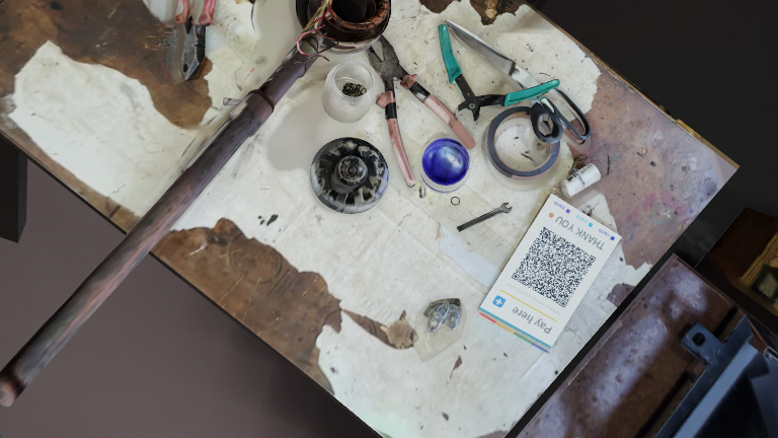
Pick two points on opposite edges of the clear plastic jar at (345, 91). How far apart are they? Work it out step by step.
Physical span: about 7.7 cm
Endpoints: (325, 84), (372, 100)
Apparent span = sqrt((372 - 325)^2 + (100 - 84)^2) = 50 px
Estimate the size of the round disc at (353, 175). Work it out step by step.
Physical span: about 12.3 cm
Endpoints: (309, 175), (388, 175)
Apparent span = 388 - 309 = 79 px
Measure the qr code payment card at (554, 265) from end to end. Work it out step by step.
Physical span: about 22.2 cm
Endpoints: (514, 329), (586, 214)
Apparent span = sqrt((586 - 514)^2 + (329 - 214)^2) = 136 px
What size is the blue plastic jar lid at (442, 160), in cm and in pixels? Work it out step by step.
Physical span: about 7.4 cm
Endpoints: (424, 151), (466, 172)
Apparent span = sqrt((466 - 424)^2 + (172 - 151)^2) = 47 px
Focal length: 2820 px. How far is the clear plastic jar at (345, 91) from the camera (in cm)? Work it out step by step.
Depth = focal length * physical span / apparent span = 2820 * 7.7 / 50 = 434.3 cm
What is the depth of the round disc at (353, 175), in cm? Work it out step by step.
Depth = focal length * physical span / apparent span = 2820 * 12.3 / 79 = 439.1 cm
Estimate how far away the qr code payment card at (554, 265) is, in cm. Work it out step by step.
Depth = focal length * physical span / apparent span = 2820 * 22.2 / 136 = 460.3 cm
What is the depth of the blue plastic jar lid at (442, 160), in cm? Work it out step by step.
Depth = focal length * physical span / apparent span = 2820 * 7.4 / 47 = 444.0 cm
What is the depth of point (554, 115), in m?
4.447
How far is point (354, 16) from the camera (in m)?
4.469
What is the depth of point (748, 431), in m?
4.244
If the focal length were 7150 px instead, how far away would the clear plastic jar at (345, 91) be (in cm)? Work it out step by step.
Depth = focal length * physical span / apparent span = 7150 * 7.7 / 50 = 1101.1 cm
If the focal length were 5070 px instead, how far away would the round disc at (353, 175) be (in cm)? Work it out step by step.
Depth = focal length * physical span / apparent span = 5070 * 12.3 / 79 = 789.4 cm
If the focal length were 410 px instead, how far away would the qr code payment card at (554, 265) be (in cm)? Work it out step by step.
Depth = focal length * physical span / apparent span = 410 * 22.2 / 136 = 66.9 cm
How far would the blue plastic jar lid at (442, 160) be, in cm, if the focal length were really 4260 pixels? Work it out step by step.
Depth = focal length * physical span / apparent span = 4260 * 7.4 / 47 = 670.7 cm
